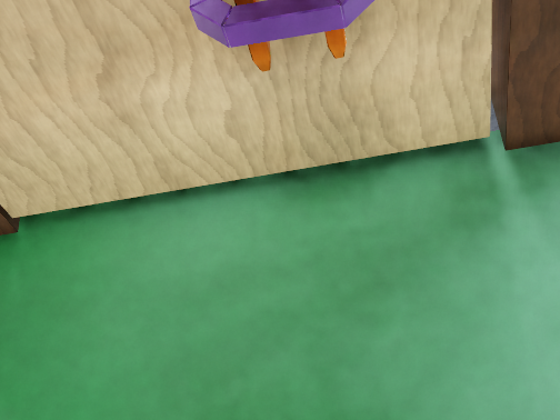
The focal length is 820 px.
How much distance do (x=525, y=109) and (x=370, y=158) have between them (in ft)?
0.158

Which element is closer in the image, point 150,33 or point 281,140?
point 150,33

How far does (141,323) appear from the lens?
24.0 centimetres

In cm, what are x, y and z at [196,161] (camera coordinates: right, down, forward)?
(-2.5, -1.4, 24.2)

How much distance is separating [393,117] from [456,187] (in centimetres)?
3.1

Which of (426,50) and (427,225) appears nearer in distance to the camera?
(426,50)

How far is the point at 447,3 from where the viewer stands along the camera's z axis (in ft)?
0.645

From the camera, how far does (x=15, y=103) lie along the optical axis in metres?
0.216

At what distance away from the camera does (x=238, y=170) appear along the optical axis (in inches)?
9.72

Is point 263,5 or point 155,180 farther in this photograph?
point 155,180

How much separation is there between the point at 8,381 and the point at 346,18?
0.502 feet

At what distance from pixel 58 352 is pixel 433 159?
4.95 inches

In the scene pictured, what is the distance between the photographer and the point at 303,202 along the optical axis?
25.1 cm

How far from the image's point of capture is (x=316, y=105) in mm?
224

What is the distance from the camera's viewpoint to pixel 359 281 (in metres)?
0.233

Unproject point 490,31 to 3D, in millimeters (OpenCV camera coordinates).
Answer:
(52, -44, 205)

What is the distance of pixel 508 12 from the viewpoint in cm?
20.4

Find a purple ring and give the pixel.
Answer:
[312, 7]
